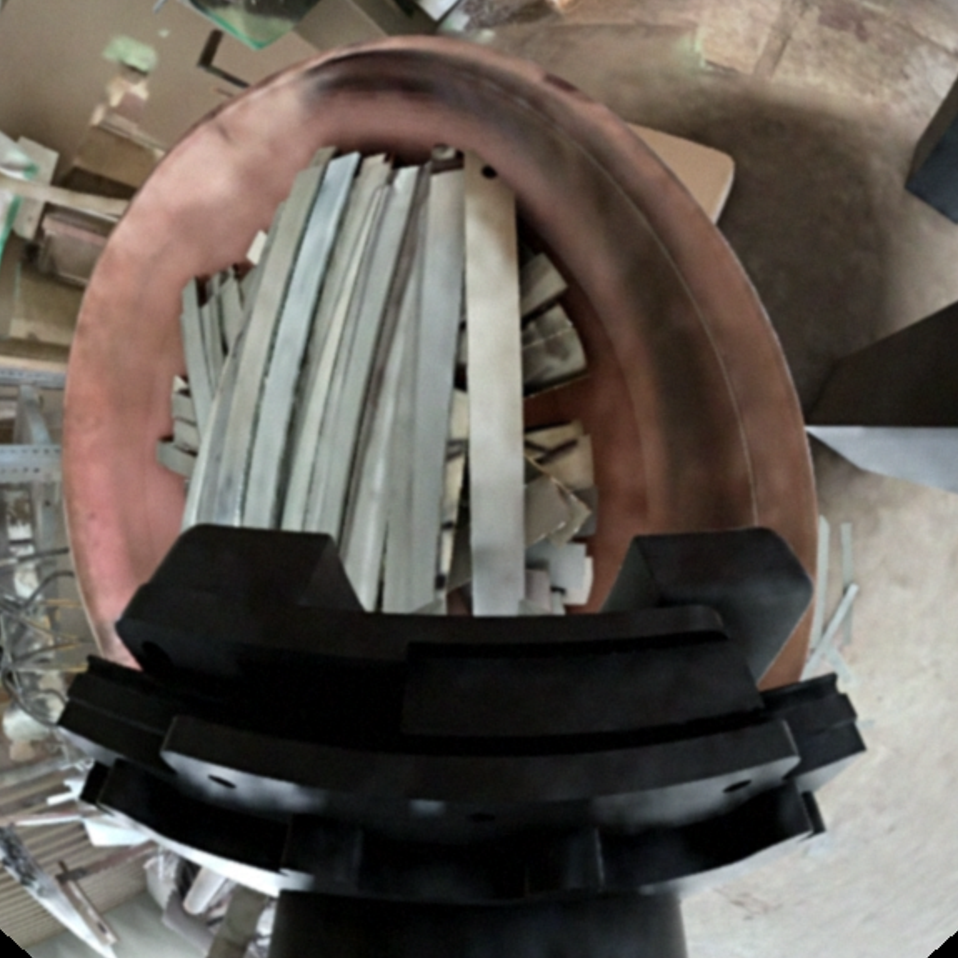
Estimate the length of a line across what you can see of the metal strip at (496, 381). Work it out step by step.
Physical span: about 2.0 cm
Opposite edges: (468, 382), (521, 381)
Span in pixels = sqrt((521 - 468)^2 + (382 - 381)^2) = 53 px
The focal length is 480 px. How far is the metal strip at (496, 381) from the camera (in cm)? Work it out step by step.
Depth = focal length * physical span / span in pixels = 480 * 2.0 / 53 = 18.1 cm
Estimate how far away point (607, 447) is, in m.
0.18
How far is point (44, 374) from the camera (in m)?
0.69
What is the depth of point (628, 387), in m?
0.17
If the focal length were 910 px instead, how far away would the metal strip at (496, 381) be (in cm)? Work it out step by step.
Depth = focal length * physical span / span in pixels = 910 * 2.0 / 53 = 34.3 cm
